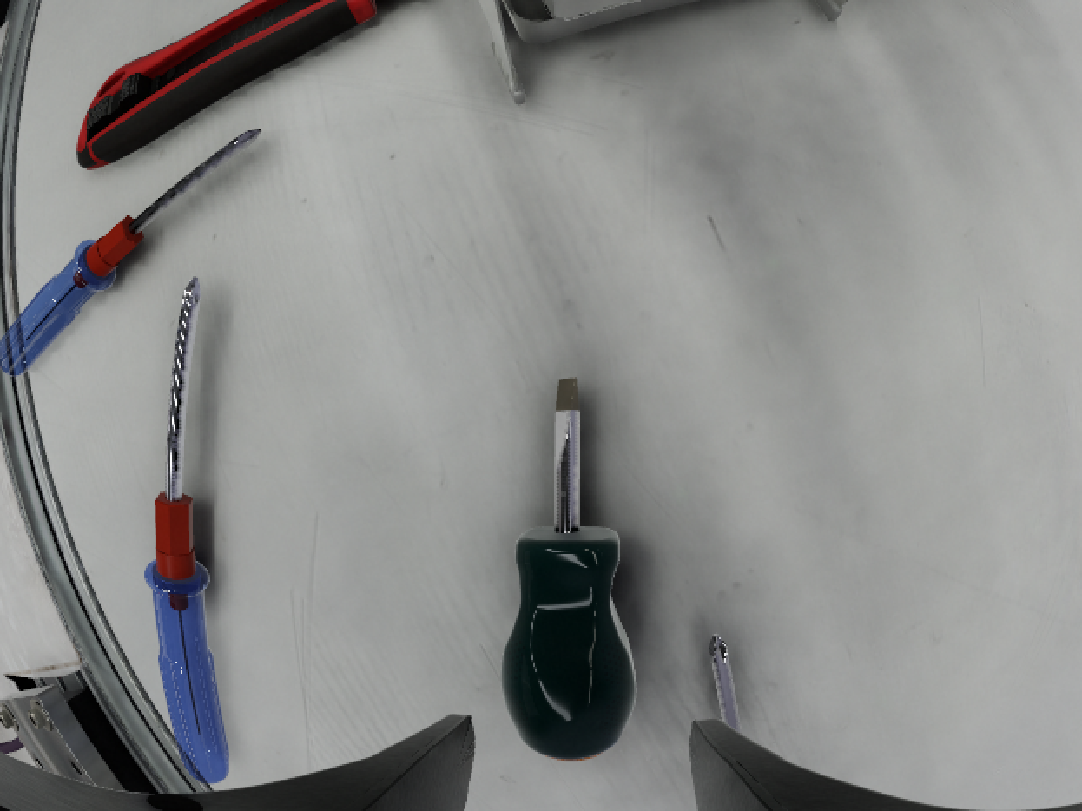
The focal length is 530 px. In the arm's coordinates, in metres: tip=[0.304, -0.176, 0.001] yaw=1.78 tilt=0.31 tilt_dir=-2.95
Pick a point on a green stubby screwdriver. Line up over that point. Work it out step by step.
Green stubby screwdriver: at (542, 676)
Where the gripper would land: (576, 692)
Error right in the image ≈ -0.007 m
Error up in the image ≈ 0.004 m
Image right, in the arm's axes = (cos(yaw), sin(yaw)) = (cos(1.78), sin(1.78)) = (-0.208, 0.978)
Image up, in the arm's axes = (-sin(yaw), cos(yaw)) = (-0.978, -0.208)
Move = error right * image right + error up * image up = -0.007 * (-0.208, 0.978) + 0.004 * (-0.978, -0.208) = (-0.002, -0.008) m
Goal = tip + move = (0.304, -0.176) + (-0.002, -0.008) = (0.302, -0.184) m
Distance to move = sqrt((-0.002)^2 + (-0.008)^2) = 0.008 m
Lined up before the move (within 0.02 m)? 0.008 < 0.02, so yes
